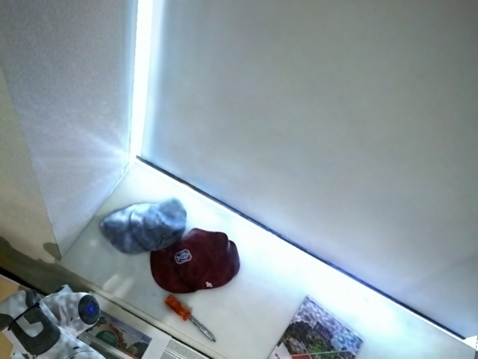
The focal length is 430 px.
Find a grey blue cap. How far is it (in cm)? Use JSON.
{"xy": [130, 236], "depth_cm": 131.9}
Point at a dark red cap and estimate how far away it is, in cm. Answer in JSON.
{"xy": [170, 264], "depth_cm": 131.3}
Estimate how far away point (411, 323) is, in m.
1.430
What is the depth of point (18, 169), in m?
0.867
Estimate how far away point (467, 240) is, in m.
1.046
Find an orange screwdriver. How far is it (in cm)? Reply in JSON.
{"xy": [185, 314], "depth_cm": 124.4}
